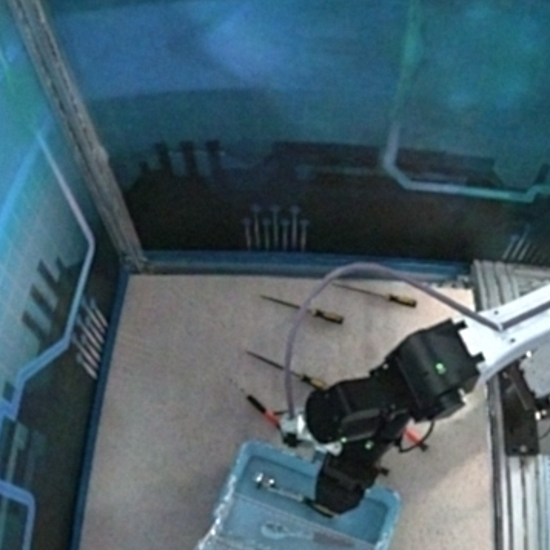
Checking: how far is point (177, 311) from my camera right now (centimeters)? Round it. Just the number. 100
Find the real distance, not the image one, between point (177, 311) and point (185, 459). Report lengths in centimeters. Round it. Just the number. 30
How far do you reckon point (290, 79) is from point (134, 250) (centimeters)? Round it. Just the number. 52
